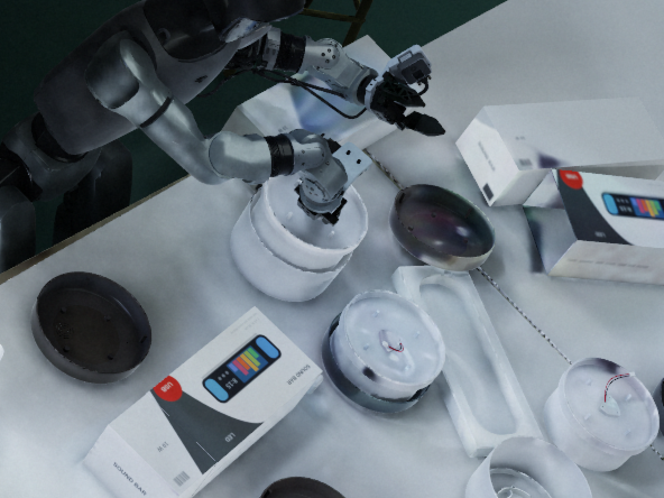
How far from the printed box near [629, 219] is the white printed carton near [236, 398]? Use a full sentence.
As the crow flies, the white printed carton near [236, 398] to the printed box near [629, 219] is 0.91 metres.

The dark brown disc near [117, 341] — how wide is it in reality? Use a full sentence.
The dark brown disc near [117, 341] is approximately 0.18 metres in width.

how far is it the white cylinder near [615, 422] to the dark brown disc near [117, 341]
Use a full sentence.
The direct distance between the white cylinder near [615, 422] and the dark brown disc near [117, 341] works out to 0.80 metres.

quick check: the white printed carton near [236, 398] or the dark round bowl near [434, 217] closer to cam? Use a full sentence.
Of the white printed carton near [236, 398] and the dark round bowl near [434, 217], the camera is closer to the white printed carton.

